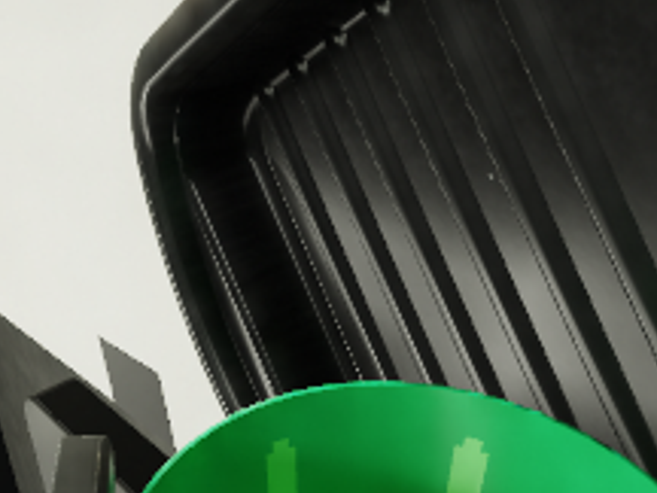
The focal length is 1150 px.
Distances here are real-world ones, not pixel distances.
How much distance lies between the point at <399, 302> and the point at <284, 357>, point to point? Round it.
~0.04 m
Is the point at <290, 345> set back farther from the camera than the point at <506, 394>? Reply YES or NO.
YES
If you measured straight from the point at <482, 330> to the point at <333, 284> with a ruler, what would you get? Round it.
~0.05 m
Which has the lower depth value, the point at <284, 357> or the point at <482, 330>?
the point at <482, 330>
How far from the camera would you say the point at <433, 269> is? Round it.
~0.25 m
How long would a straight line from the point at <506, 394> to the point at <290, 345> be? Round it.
~0.06 m
